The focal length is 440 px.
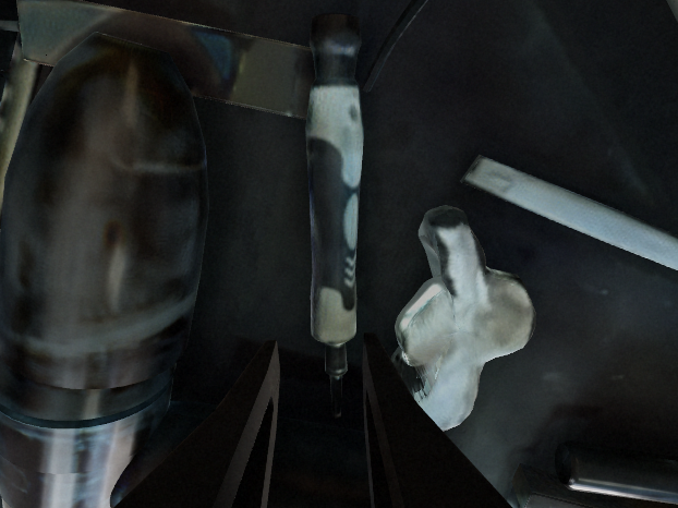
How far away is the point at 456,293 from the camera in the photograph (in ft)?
0.430

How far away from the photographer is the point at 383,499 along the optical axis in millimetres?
103

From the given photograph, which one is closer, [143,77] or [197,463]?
[197,463]

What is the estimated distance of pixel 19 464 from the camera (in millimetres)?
129

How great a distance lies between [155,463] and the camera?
14.3 centimetres

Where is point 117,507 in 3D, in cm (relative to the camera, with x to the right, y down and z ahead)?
(-3.4, 3.9, 6.7)

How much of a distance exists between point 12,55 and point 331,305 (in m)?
0.124

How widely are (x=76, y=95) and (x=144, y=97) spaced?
0.014 m

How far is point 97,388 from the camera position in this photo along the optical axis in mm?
121

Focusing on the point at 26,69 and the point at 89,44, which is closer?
the point at 89,44

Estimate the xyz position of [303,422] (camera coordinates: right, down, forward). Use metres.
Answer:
(-0.013, 0.062, 0.163)

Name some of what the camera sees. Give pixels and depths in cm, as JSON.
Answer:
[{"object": "small white crumpled tissue", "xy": [446, 333], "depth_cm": 13.6}, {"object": "precision screwdriver", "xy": [327, 137], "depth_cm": 12.7}]

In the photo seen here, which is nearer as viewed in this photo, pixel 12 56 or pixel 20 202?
pixel 20 202

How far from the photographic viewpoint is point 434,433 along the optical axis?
80 mm

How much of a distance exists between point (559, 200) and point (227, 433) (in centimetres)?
11.7

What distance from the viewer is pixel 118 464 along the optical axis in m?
0.140

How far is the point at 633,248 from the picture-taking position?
14.1 centimetres

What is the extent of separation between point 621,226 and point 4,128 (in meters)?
0.198
